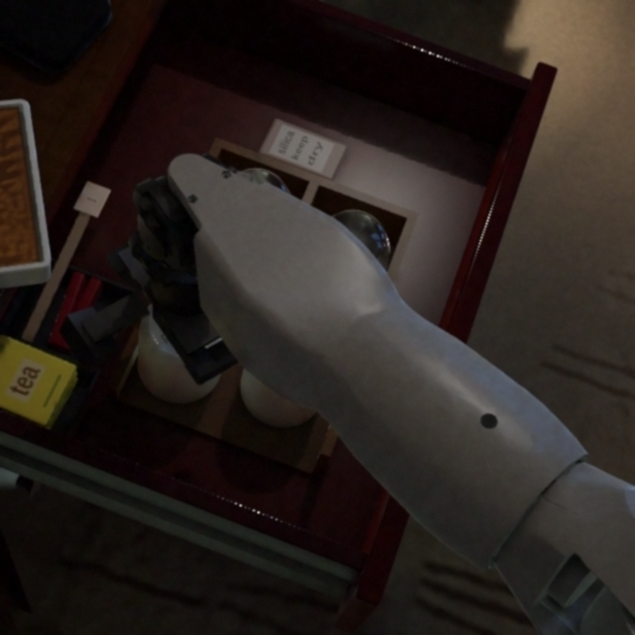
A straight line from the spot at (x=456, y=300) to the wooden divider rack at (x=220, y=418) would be 23.8 centimeters long.
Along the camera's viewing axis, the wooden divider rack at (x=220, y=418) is 113.6 centimeters out.
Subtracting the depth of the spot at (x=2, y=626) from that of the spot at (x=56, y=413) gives -58.9 centimeters.
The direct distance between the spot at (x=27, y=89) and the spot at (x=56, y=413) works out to 28.1 centimeters.
